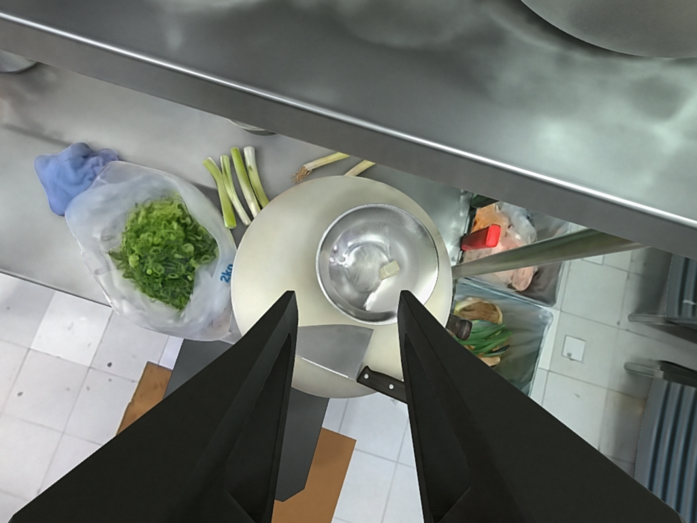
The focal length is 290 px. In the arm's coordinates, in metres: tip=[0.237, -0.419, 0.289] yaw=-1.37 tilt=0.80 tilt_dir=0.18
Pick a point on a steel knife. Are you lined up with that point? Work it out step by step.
Steel knife: at (337, 349)
Where the gripper would land if lowered vertically: (343, 299)
Error right in the image ≈ -0.009 m
Error up in the image ≈ -0.078 m
Image right, in the arm's axes = (cos(yaw), sin(yaw)) = (cos(-1.37), sin(-1.37)) = (0.199, -0.980)
Image up, in the arm's axes = (-sin(yaw), cos(yaw)) = (0.980, 0.199)
Move = error right × image right + error up × image up = -0.009 × (0.199, -0.980) + (-0.078) × (0.980, 0.199) = (-0.078, -0.007) m
Goal = tip + move = (0.237, -0.419) + (-0.078, -0.007) = (0.159, -0.426) m
Distance to move = √((-0.078)² + (-0.007)²) = 0.078 m
Lined up (within 0.02 m)? 0.078 ≥ 0.02, so no
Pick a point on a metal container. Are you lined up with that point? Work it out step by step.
Metal container: at (337, 252)
Where the gripper would land if lowered vertically: (343, 299)
Error right in the image ≈ -0.008 m
Error up in the image ≈ 0.075 m
Image right, in the arm's axes = (cos(yaw), sin(yaw)) = (cos(-1.37), sin(-1.37)) = (0.199, -0.980)
Image up, in the arm's axes = (-sin(yaw), cos(yaw)) = (0.980, 0.199)
Move = error right × image right + error up × image up = -0.008 × (0.199, -0.980) + 0.075 × (0.980, 0.199) = (0.072, 0.023) m
Goal = tip + move = (0.237, -0.419) + (0.072, 0.023) = (0.309, -0.396) m
Distance to move = √(0.072² + 0.023²) = 0.076 m
Lined up (within 0.02 m)? 0.076 ≥ 0.02, so no
